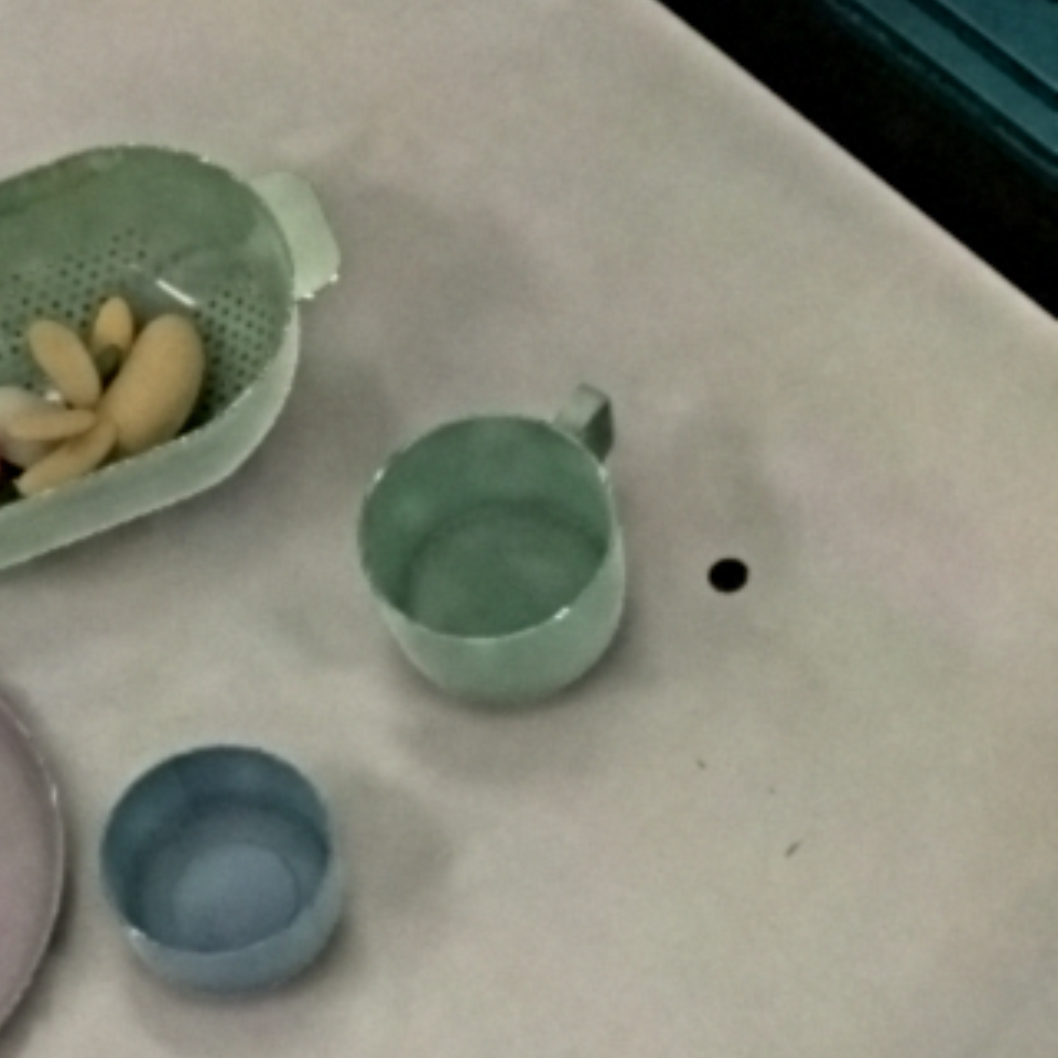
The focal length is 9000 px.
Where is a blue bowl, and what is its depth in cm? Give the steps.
Position in the image: (246, 874)
Edges: (169, 757), (281, 981)
Apparent span = sqrt((281 - 169)^2 + (981 - 757)^2) = 250 px
Physical span: about 12.0 cm
Depth = focal length * physical span / apparent span = 9000 * 12.0 / 250 = 432.0 cm
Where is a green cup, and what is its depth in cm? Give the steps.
Position in the image: (487, 593)
Edges: (483, 413), (498, 700)
Apparent span = sqrt((498 - 483)^2 + (700 - 413)^2) = 287 px
Physical span: about 13.8 cm
Depth = focal length * physical span / apparent span = 9000 * 13.8 / 287 = 432.8 cm
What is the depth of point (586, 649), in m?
4.305
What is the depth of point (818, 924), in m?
4.239
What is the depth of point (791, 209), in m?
4.444
